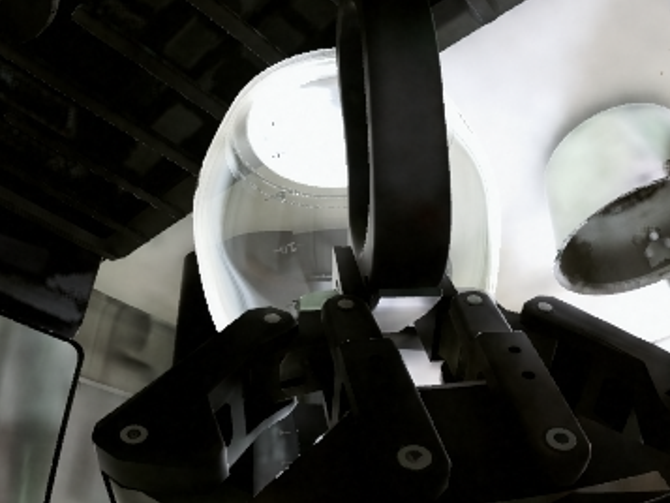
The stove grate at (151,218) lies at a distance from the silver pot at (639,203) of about 413 mm.
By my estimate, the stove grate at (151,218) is 375 mm from the camera.
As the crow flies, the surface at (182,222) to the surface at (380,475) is 387 mm.
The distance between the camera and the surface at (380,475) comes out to 72 mm.
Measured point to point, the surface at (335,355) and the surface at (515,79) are 265 mm apart.
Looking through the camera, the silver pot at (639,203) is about 403 mm away.
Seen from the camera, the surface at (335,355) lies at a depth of 110 mm.
